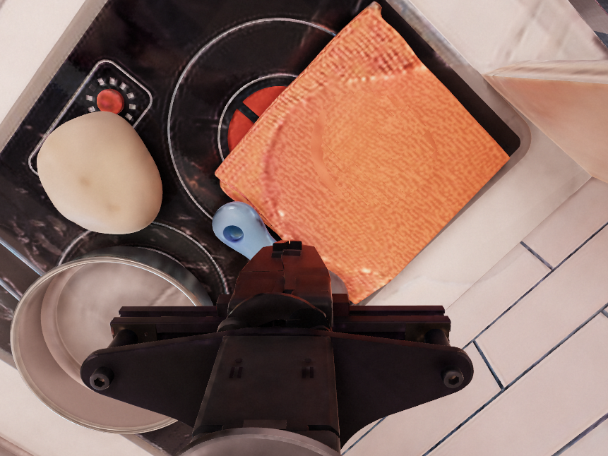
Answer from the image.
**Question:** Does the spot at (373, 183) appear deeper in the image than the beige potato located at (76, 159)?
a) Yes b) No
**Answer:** a

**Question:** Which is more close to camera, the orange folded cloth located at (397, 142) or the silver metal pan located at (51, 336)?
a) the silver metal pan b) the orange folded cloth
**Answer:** b

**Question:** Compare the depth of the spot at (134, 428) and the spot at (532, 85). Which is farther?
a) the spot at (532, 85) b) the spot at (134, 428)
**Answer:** b

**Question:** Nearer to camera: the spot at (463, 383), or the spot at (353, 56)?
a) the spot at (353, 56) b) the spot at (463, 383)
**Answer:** b

